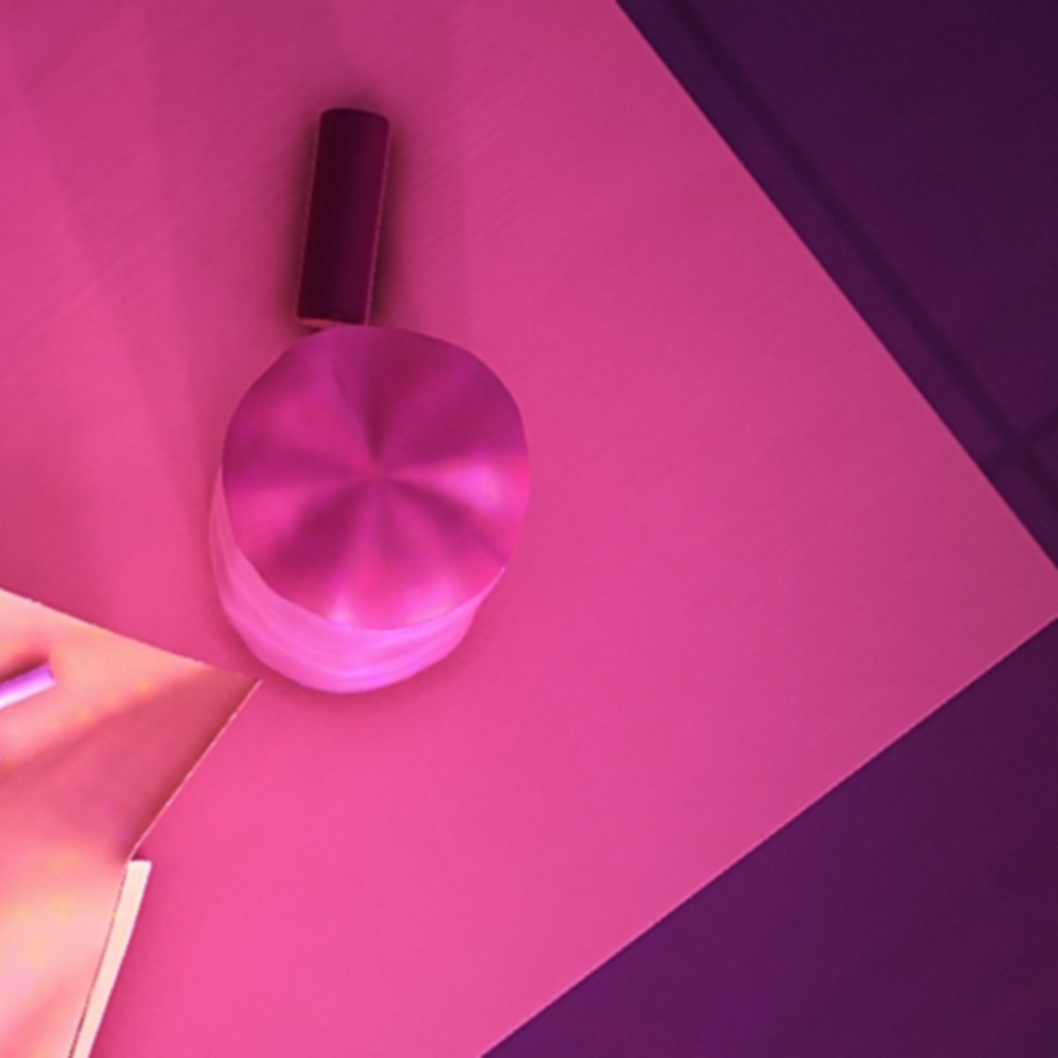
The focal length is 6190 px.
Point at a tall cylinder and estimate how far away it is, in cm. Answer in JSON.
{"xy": [382, 539], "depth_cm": 187.4}
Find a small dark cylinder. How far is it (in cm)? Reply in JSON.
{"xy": [338, 162], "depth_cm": 209.5}
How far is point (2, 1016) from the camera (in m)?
2.03
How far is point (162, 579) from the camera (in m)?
2.10
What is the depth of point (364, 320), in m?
2.10
